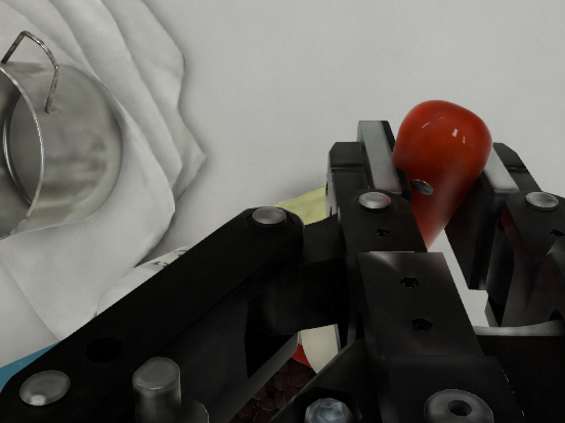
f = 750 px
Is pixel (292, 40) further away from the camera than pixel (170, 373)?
yes
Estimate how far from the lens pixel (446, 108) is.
approx. 131 mm
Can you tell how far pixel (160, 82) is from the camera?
approx. 405 mm
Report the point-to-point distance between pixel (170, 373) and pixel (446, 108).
approx. 69 mm
